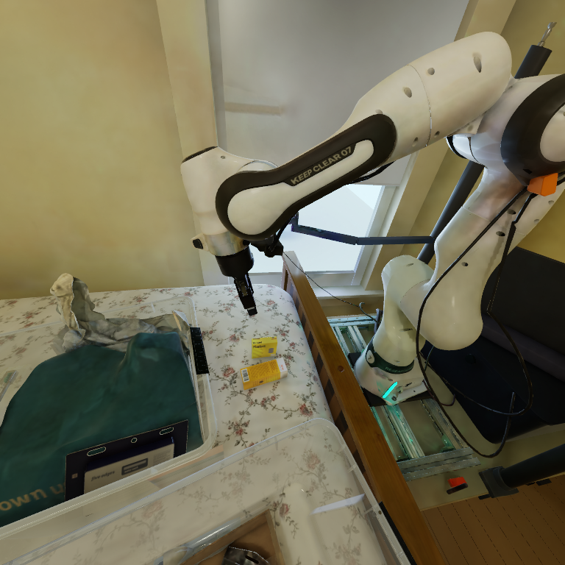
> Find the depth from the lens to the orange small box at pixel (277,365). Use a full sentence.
From the lens, the orange small box at pixel (277,365) is about 72.7 centimeters away.
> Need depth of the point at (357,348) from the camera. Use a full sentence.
From where the picture was taken, the point at (357,348) is about 84.0 centimeters away.
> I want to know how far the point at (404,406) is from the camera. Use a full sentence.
From the viewpoint of this photo, the point at (404,406) is 72.3 centimeters away.
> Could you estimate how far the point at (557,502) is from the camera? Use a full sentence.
By my estimate, the point at (557,502) is 120.8 centimeters from the camera.
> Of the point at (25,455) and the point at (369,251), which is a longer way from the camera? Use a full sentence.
Between the point at (25,455) and the point at (369,251), the more distant from the lens is the point at (369,251).
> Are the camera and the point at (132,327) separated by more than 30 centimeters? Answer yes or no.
yes
